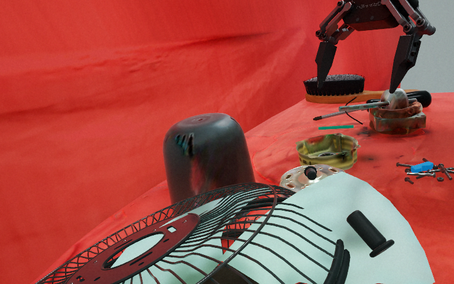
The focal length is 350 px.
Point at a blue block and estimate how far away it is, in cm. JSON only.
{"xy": [413, 170], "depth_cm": 42.4}
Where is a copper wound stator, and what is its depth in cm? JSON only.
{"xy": [392, 126], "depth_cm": 53.3}
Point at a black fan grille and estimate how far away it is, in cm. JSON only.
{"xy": [94, 270], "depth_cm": 23.9}
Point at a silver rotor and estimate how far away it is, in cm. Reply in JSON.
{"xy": [399, 99], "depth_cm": 53.1}
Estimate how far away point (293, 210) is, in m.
0.208
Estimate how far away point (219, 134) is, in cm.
38.5
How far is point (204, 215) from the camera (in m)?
0.260
